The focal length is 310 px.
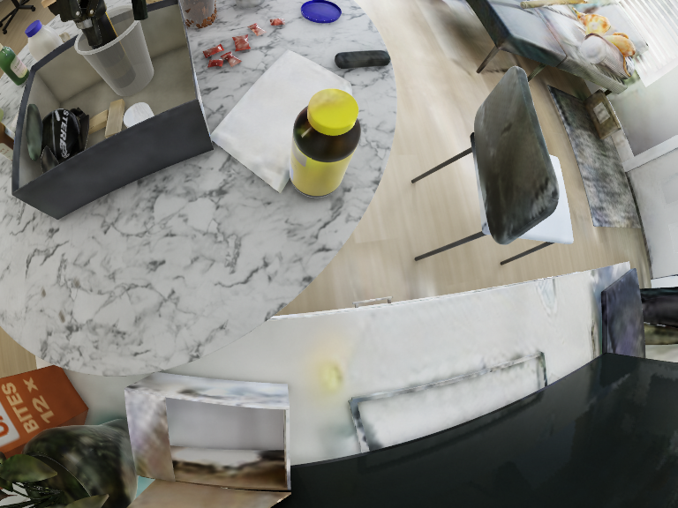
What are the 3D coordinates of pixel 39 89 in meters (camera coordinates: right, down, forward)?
(-0.536, -0.294, 0.304)

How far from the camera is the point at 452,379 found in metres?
0.550

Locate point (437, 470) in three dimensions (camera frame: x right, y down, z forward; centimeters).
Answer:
(14.8, 32.7, 36.9)

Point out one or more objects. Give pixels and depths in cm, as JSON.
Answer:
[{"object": "carton", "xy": [236, 440], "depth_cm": 46.9}, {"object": "grey chair", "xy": [523, 183], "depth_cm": 59.0}]

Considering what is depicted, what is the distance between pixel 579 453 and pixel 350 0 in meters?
0.975

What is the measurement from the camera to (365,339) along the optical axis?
54.9cm

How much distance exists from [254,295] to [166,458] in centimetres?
29.0

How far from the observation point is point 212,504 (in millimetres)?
279

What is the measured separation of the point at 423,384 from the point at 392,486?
0.226m

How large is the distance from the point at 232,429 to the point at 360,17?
2.855 ft

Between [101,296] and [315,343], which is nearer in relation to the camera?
[101,296]

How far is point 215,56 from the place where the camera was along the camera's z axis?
457mm

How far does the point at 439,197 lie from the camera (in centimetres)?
132.5

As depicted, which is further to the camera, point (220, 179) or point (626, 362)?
point (626, 362)

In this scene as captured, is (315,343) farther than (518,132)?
No

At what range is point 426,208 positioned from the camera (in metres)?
1.304

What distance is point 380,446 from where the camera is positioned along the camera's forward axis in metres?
0.515

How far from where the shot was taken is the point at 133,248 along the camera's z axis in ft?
1.244
